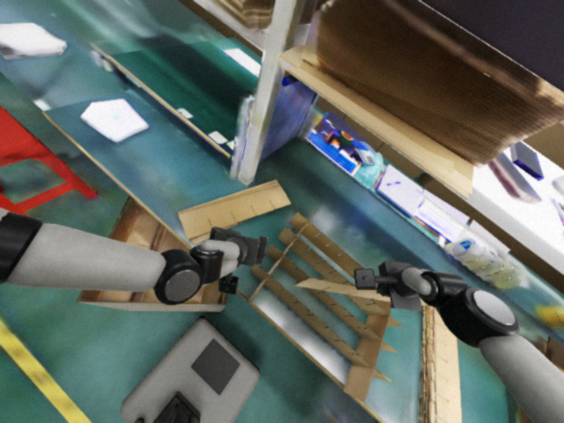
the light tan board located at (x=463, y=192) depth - 14.5 inches
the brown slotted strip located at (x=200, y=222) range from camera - 26.8 inches
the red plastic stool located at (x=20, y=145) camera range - 37.7 inches
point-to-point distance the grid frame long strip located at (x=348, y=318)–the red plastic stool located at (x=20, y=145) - 66.3 inches
